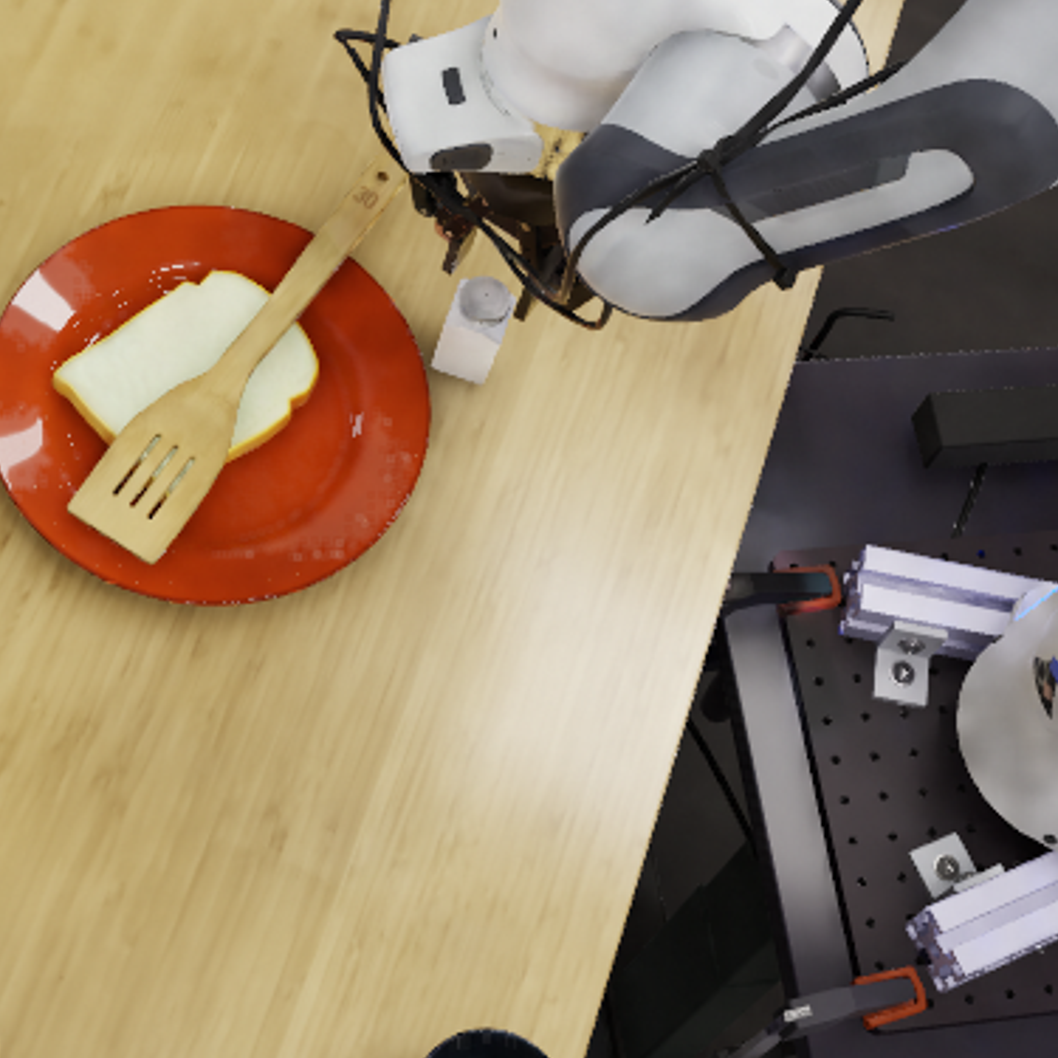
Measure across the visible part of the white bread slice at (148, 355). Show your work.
True size ≈ 13.0 cm
Opposite edges: (79, 408), (250, 280)
Size in the image = √((250 − 79)² + (408 − 280)²) = 214 px
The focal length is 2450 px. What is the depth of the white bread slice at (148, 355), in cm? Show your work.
Distance from the camera = focal length × true size ÷ size in the image = 2450 × 13.0 ÷ 214 = 148.8 cm
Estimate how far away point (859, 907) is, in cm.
145.4
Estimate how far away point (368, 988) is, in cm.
130.3
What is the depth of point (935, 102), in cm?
96.5
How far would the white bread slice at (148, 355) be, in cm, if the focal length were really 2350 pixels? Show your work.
Distance from the camera = focal length × true size ÷ size in the image = 2350 × 13.0 ÷ 214 = 142.8 cm
